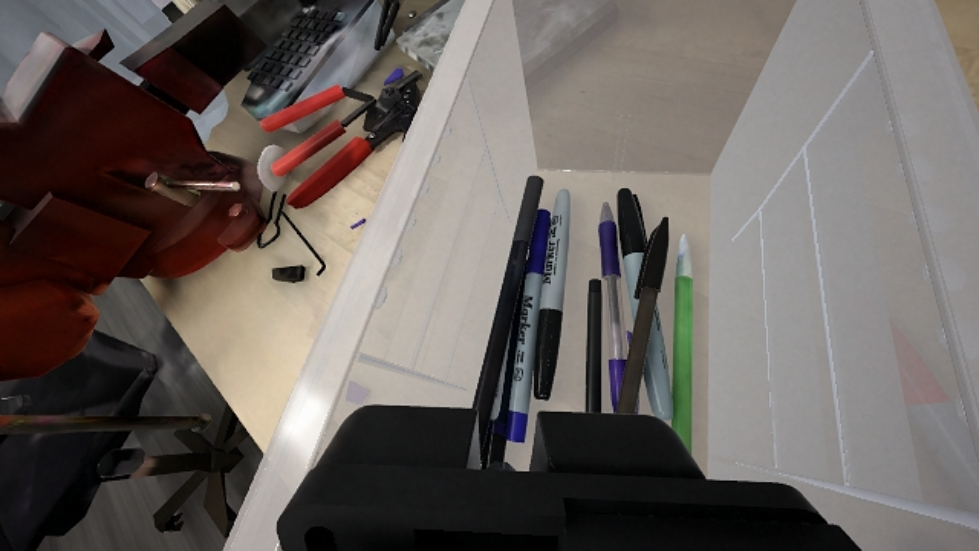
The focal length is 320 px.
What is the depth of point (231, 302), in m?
0.27
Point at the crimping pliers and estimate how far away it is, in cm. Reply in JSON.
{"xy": [320, 101], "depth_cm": 31.2}
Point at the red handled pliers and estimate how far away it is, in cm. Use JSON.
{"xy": [369, 146], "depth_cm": 30.0}
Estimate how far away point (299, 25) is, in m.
0.36
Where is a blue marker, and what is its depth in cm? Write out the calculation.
Pixel: (516, 430)
Opposite edges: (515, 442), (536, 272)
Apparent size = sqrt((536 - 515)^2 + (442 - 272)^2) = 171 px
True size ≈ 9.3 cm
Depth = focal length * true size / apparent size = 320 * 9.3 / 171 = 17.4 cm
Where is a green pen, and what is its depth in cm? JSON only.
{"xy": [679, 375], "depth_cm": 15.9}
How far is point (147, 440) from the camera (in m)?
1.36
